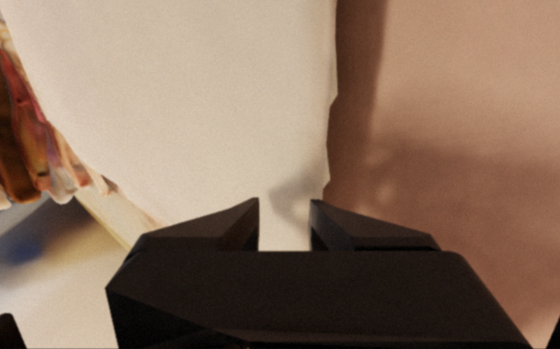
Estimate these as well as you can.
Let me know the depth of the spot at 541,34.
0.089 m

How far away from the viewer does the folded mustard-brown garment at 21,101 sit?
0.373 m

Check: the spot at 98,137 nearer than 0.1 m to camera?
no

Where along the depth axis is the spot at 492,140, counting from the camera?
0.113 m

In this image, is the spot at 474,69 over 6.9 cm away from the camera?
yes

